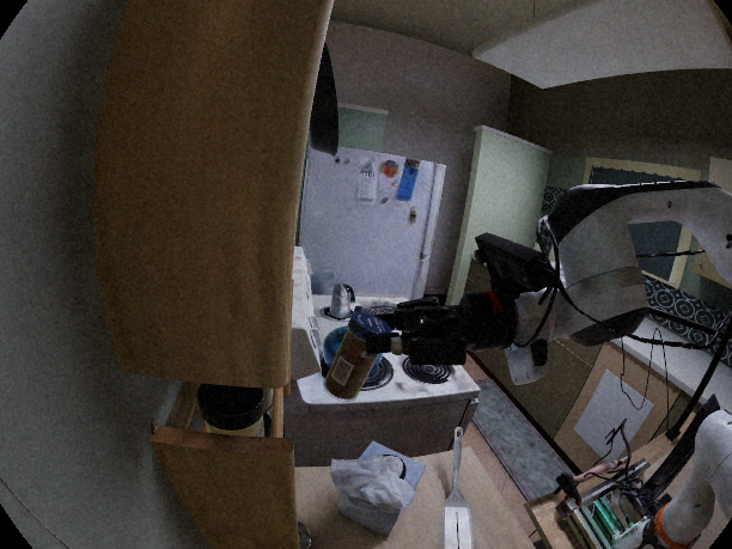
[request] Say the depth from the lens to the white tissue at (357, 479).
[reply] Seen from the camera, the white tissue at (357, 479) lies at a depth of 40.7 centimeters.
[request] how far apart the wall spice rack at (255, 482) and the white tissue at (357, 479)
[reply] A straight line from the wall spice rack at (255, 482) to the white tissue at (357, 479) would be 30.6 centimeters long.
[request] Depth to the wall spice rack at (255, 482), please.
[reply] The range from the camera to the wall spice rack at (255, 482) is 16.8 centimeters.
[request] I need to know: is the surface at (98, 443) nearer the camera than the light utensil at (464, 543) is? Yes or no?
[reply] yes
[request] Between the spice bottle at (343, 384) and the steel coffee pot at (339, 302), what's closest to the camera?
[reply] In the comparison between the spice bottle at (343, 384) and the steel coffee pot at (339, 302), the closer to the camera is the spice bottle.
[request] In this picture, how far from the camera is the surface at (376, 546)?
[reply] The depth of the surface at (376, 546) is 39.2 centimeters.
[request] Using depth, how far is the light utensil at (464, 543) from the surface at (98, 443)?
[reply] Straight-line distance, the light utensil at (464, 543) to the surface at (98, 443): 61.5 centimeters.
